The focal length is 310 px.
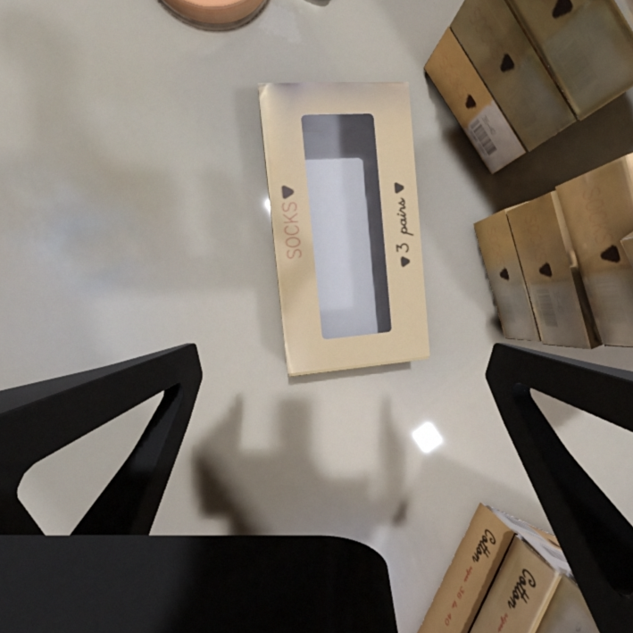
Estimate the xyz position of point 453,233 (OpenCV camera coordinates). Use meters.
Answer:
(0.109, -0.065, 0.239)

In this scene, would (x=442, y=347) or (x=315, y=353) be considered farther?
(x=442, y=347)

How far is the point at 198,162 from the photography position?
21.8 cm

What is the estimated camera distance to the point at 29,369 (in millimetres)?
209

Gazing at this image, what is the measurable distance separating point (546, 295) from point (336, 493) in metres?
0.205

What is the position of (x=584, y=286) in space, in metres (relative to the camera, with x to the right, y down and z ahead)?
(0.156, -0.017, 0.174)

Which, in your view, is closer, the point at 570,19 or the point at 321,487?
the point at 570,19

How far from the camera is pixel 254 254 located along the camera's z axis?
0.733 ft

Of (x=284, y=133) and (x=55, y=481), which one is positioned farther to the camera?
(x=55, y=481)

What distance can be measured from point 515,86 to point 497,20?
0.035 meters

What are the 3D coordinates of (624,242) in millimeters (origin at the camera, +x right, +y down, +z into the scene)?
(138, -33, 134)

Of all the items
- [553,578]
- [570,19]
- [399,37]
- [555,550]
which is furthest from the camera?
[399,37]

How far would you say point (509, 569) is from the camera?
201mm

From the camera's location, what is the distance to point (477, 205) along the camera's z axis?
9.48 inches

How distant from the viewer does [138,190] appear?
215mm

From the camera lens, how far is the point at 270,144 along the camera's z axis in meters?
0.188

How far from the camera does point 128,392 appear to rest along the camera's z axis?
0.069 metres

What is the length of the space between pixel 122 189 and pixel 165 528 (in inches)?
9.47

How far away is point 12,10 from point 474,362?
15.73 inches

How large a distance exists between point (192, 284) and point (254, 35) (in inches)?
7.10

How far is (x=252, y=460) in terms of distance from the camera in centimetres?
22.6

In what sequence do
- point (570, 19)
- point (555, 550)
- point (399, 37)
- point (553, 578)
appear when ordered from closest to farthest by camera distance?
point (570, 19), point (553, 578), point (555, 550), point (399, 37)

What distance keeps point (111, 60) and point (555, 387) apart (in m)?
0.304
